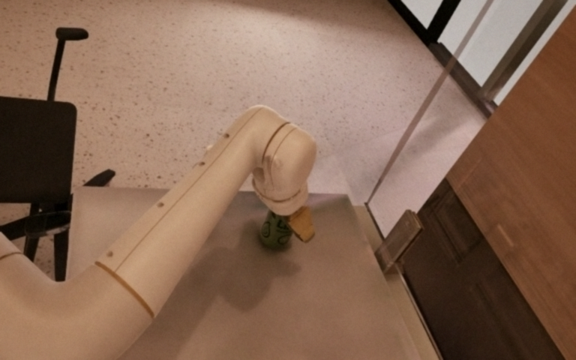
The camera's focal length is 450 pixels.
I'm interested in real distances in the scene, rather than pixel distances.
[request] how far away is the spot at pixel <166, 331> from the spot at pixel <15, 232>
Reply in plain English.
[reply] The estimated distance from the spot at pixel <166, 331> to the spot at pixel <15, 232> is 43.8 inches.
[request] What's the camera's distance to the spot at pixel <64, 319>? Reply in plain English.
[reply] The spot at pixel <64, 319> sits 16.8 inches from the camera.
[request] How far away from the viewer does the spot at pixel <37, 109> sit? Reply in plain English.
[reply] From where the picture was taken, the spot at pixel <37, 109> is about 58.9 inches away.
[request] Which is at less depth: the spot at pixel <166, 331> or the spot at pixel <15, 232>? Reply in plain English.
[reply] In the depth comparison of the spot at pixel <166, 331> and the spot at pixel <15, 232>, the closer one is the spot at pixel <166, 331>.
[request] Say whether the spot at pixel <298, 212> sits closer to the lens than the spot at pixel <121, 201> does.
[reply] yes
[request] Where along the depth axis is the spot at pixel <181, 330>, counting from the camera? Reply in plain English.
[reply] By my estimate, the spot at pixel <181, 330> is 29.5 inches from the camera.
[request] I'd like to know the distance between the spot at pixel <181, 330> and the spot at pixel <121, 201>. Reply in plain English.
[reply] Straight-line distance, the spot at pixel <181, 330> to the spot at pixel <121, 201>: 11.7 inches.
